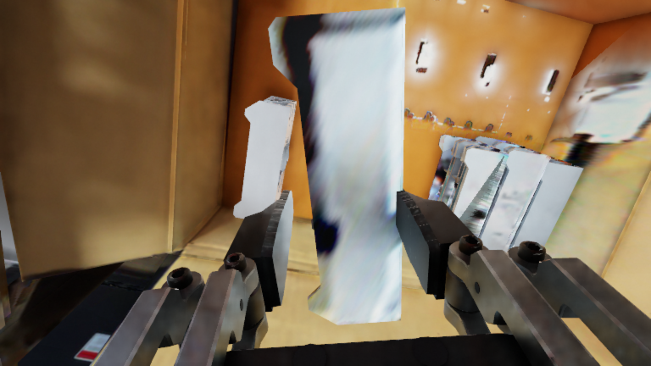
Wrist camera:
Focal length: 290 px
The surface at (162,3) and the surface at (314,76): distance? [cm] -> Looks like 18.0 centimetres.
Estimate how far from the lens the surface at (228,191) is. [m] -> Depth: 0.400 metres.
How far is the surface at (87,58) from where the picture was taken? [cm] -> About 19.4 centimetres from the camera.
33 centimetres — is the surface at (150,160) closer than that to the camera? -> Yes.
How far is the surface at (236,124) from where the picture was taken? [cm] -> 36.8 centimetres from the camera.
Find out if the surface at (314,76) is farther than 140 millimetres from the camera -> No.
